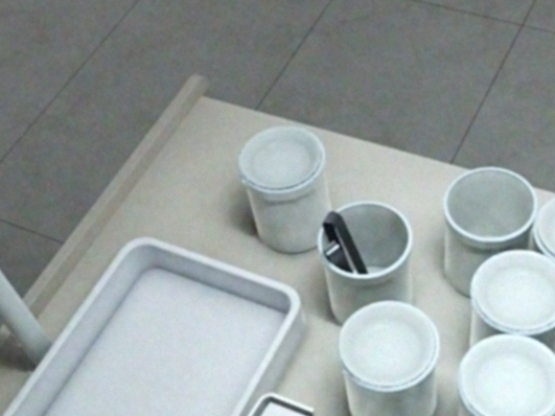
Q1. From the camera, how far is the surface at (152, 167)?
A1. around 1327 millimetres

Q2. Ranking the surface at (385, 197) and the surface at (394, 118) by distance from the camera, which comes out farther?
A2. the surface at (394, 118)

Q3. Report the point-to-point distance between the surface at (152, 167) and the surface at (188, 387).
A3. around 364 millimetres

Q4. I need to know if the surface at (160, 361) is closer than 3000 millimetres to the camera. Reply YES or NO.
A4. YES

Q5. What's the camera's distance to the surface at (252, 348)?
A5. around 1112 millimetres

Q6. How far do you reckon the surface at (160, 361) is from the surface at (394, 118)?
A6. around 1597 millimetres

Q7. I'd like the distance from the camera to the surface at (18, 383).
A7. around 1139 millimetres

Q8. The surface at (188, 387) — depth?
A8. around 1093 millimetres

